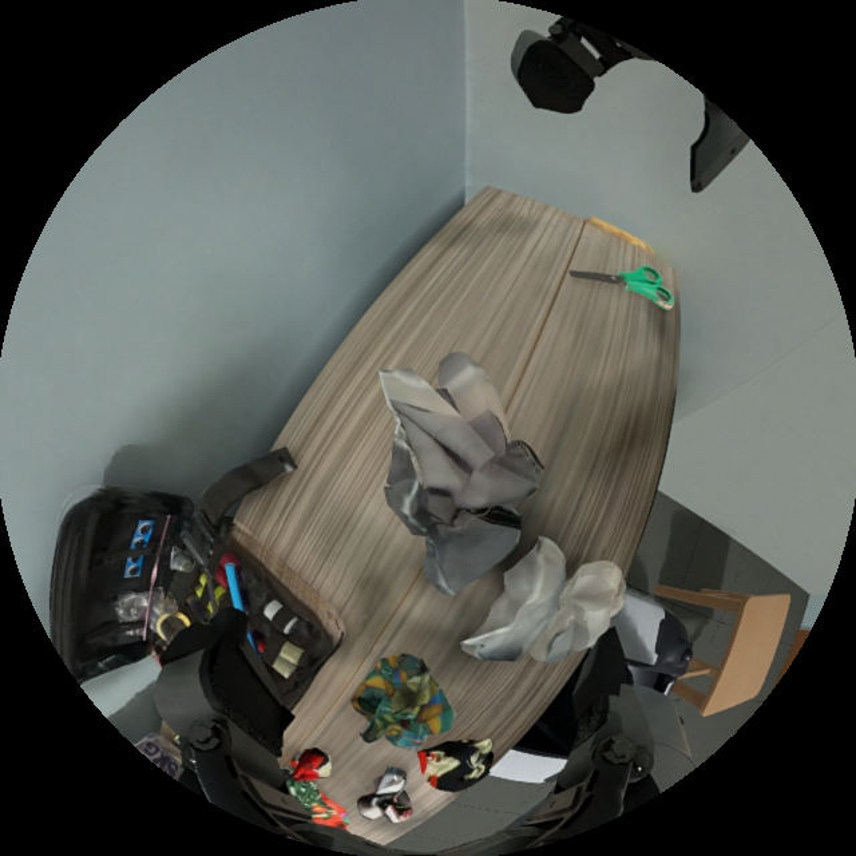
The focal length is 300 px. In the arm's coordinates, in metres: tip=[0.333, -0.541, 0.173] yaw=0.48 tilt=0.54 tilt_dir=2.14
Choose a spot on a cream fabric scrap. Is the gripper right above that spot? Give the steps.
Cream fabric scrap: at (578, 607)
Where the gripper would land: (435, 585)
Gap right in the image ≈ 0.082 m
Gap up in the image ≈ -0.011 m
Image right, in the arm's axes = (cos(yaw), sin(yaw)) = (cos(0.48), sin(0.48)) = (0.887, 0.462)
Image up, in the arm's axes = (-sin(yaw), cos(yaw)) = (-0.462, 0.887)
Move = gap right * image right + gap up * image up = 0.082 * (0.887, 0.462) + (-0.011) * (-0.462, 0.887) = (0.078, 0.028) m
Target = tip + move = (0.333, -0.541) + (0.078, 0.028) = (0.411, -0.513) m
Length of the move = sqrt(0.078^2 + 0.028^2) = 0.083 m
Lined up (within 0.02 m)? 0.083 >= 0.02, so no
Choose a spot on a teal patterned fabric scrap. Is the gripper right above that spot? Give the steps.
Teal patterned fabric scrap: at (415, 696)
Where the gripper would land: (435, 585)
Gap right in the image ≈ -0.012 m
Gap up in the image ≈ -0.079 m
Image right, in the arm's axes = (cos(yaw), sin(yaw)) = (cos(0.48), sin(0.48)) = (0.887, 0.462)
Image up, in the arm's axes = (-sin(yaw), cos(yaw)) = (-0.462, 0.887)
Move = gap right * image right + gap up * image up = -0.012 * (0.887, 0.462) + (-0.079) * (-0.462, 0.887) = (0.026, -0.076) m
Target = tip + move = (0.333, -0.541) + (0.026, -0.076) = (0.359, -0.617) m
Length of the move = sqrt(0.026^2 + (-0.076)^2) = 0.080 m
Lined up (within 0.02 m)? 0.080 >= 0.02, so no
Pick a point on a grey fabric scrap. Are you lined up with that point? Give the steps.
Grey fabric scrap: at (455, 488)
Where the gripper would land: (435, 585)
Gap right in the image ≈ 0.013 m
Gap up in the image ≈ 0.061 m
Image right, in the arm's axes = (cos(yaw), sin(yaw)) = (cos(0.48), sin(0.48)) = (0.887, 0.462)
Image up, in the arm's axes = (-sin(yaw), cos(yaw)) = (-0.462, 0.887)
Move = gap right * image right + gap up * image up = 0.013 * (0.887, 0.462) + 0.061 * (-0.462, 0.887) = (-0.017, 0.060) m
Target = tip + move = (0.333, -0.541) + (-0.017, 0.060) = (0.316, -0.481) m
Length of the move = sqrt((-0.017)^2 + 0.060^2) = 0.062 m
Lined up (within 0.02 m)? 0.062 >= 0.02, so no
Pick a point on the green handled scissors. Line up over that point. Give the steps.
Green handled scissors: at (653, 286)
Where the gripper would land: (435, 585)
Gap right in the image ≈ 0.256 m
Gap up in the image ≈ 0.275 m
Image right, in the arm's axes = (cos(yaw), sin(yaw)) = (cos(0.48), sin(0.48)) = (0.887, 0.462)
Image up, in the arm's axes = (-sin(yaw), cos(yaw)) = (-0.462, 0.887)
Move = gap right * image right + gap up * image up = 0.256 * (0.887, 0.462) + 0.275 * (-0.462, 0.887) = (0.100, 0.362) m
Target = tip + move = (0.333, -0.541) + (0.100, 0.362) = (0.433, -0.179) m
Length of the move = sqrt(0.100^2 + 0.362^2) = 0.376 m
Already lined up (within 0.02 m)? 0.376 >= 0.02, so no
